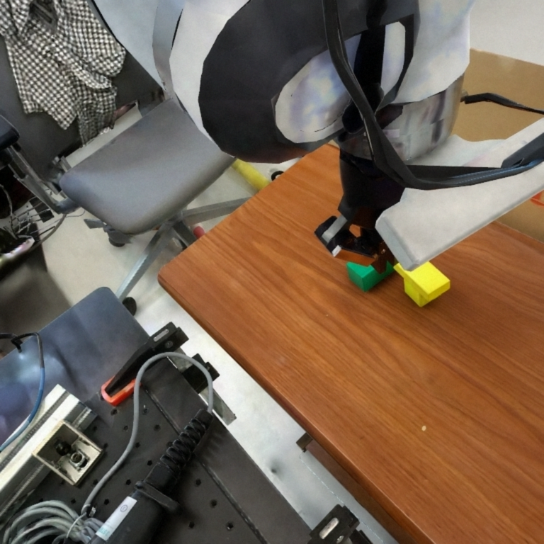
- What is the distance between the camera and the black handheld controller near x=146, y=514? A rough figure will do. Answer in a sentence.
- The black handheld controller near x=146, y=514 appears at a camera distance of 42 cm.
- Which of the surface at x=472, y=468 and the surface at x=223, y=67 is at the greater distance from the camera? Answer in a sentence.
- Of the surface at x=472, y=468 and the surface at x=223, y=67, the more distant from the viewpoint is the surface at x=472, y=468.
- Camera distance of the surface at x=161, y=355? A rough figure will do. Answer in a sentence.
- By my estimate, the surface at x=161, y=355 is 53 cm from the camera.
- What's the camera's distance to the surface at x=470, y=93? A rough figure will do. Answer in a sentence.
- Seen from the camera, the surface at x=470, y=93 lies at a depth of 63 cm.
- How far is the surface at x=99, y=195 from where the picture was taken? A rough figure will do. Answer in a sentence.
- Looking through the camera, the surface at x=99, y=195 is about 127 cm away.
- Check: the surface at x=392, y=435 nearer than 90 cm to camera? (yes/no)
- Yes
- What is the depth value of the surface at x=541, y=521? A rough figure will do. Answer in a sentence.
- The surface at x=541, y=521 lies at roughly 41 cm from the camera.
- Give an estimate of the distance between the surface at x=472, y=468 and the surface at x=470, y=93. A rough figure will do. Answer in a sentence.
- The 3D distance between the surface at x=472, y=468 and the surface at x=470, y=93 comes to 45 cm.
